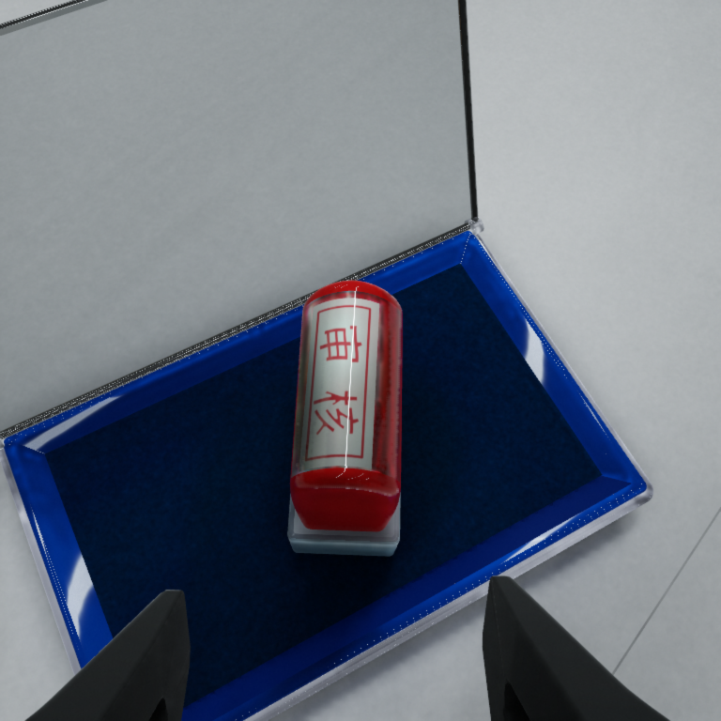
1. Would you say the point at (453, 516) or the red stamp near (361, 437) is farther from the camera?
The point at (453, 516).
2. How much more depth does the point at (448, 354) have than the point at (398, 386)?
55mm.
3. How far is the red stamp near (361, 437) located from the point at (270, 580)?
60mm.
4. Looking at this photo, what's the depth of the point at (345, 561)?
166mm.
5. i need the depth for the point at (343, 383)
125mm.
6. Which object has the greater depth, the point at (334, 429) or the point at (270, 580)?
The point at (270, 580).
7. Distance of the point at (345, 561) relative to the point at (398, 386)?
54mm.
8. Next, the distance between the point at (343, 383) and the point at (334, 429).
8mm.
